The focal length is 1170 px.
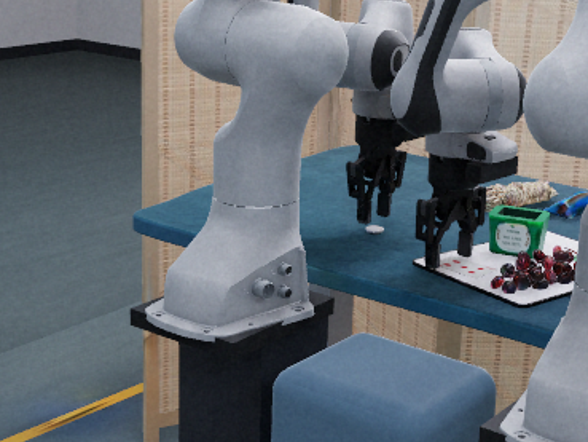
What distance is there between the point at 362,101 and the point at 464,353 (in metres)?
0.879

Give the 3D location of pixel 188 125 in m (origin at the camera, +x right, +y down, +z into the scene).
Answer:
(-0.233, -0.212, 2.611)

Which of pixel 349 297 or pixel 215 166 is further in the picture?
pixel 349 297

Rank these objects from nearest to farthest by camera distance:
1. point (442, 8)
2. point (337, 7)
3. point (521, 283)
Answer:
point (442, 8) < point (521, 283) < point (337, 7)

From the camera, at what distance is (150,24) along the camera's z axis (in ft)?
8.182

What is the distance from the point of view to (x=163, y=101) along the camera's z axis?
2561mm

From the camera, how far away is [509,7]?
2296mm

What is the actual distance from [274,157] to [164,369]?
1.397m

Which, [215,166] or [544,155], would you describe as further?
[544,155]

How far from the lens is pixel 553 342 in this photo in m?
1.201

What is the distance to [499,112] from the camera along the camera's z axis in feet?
5.026

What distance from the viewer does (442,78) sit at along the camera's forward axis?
149.7 cm

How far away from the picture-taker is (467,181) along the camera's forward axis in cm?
161.8

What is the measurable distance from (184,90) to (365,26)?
96.1 centimetres

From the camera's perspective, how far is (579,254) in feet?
3.946

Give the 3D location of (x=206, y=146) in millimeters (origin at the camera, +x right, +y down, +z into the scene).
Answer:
(-197, -169, 2648)

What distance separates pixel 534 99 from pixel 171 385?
1789 mm
